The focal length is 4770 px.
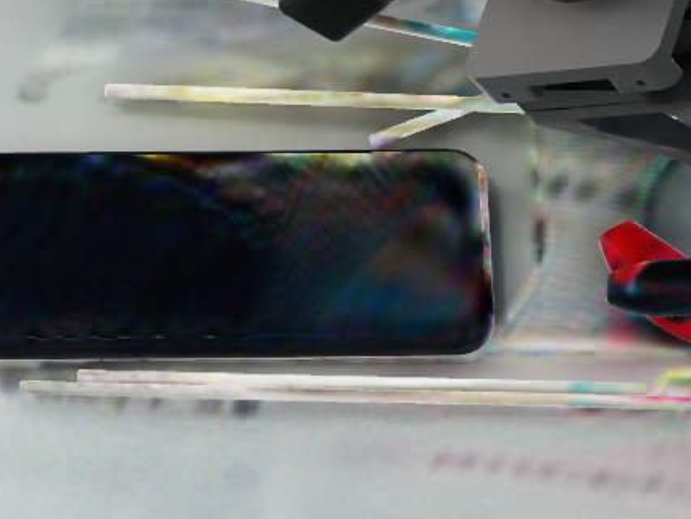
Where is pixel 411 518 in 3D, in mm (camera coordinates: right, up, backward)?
(18, -72, -1336)

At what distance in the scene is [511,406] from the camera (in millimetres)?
1360

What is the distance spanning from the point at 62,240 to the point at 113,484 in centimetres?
8.1

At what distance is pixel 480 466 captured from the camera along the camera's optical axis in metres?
1.347

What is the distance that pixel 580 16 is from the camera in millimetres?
1298

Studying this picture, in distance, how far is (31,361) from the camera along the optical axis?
1369mm

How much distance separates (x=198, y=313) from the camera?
53.77 inches

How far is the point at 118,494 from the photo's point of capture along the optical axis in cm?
134.0

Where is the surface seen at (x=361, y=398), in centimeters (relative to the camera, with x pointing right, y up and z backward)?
(0.5, -3.9, -135.5)

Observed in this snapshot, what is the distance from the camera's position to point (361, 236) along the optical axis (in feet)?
4.541

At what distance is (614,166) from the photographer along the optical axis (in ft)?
4.647
